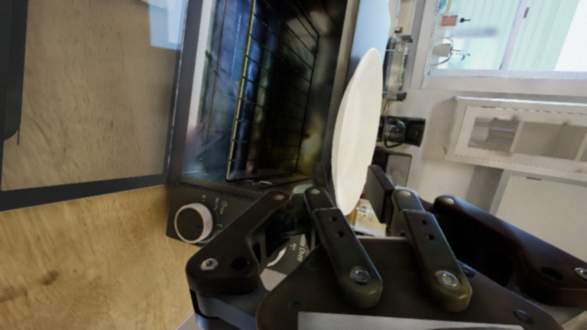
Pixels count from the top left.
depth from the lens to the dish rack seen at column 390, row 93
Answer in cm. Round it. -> 158 centimetres
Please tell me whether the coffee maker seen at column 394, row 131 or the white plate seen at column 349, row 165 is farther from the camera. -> the coffee maker
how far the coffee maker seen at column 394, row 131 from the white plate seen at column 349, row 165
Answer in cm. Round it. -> 153 centimetres
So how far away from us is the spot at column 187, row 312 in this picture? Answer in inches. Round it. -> 16 inches
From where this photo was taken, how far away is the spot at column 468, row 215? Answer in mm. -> 107 millimetres
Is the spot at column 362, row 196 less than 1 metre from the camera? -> no
